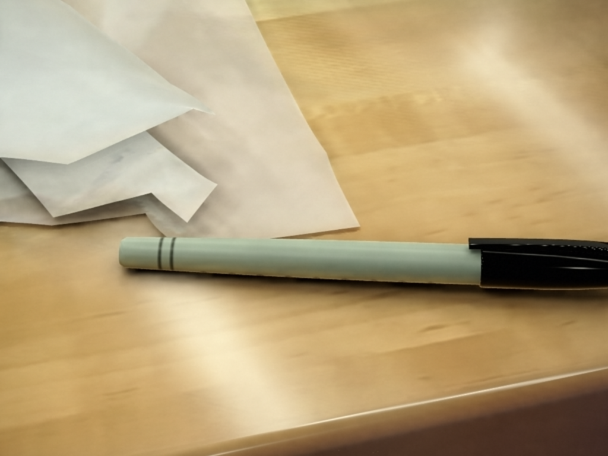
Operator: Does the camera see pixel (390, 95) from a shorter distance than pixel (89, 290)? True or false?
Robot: false
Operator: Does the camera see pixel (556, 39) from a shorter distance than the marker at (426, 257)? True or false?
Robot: false
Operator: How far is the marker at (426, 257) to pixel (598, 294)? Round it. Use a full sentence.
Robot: Measured in 3D, the distance from the marker at (426, 257) to pixel (598, 294) is 4 centimeters.
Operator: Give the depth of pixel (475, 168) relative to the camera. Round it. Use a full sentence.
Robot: In camera coordinates, pixel (475, 168) has a depth of 39 centimeters.
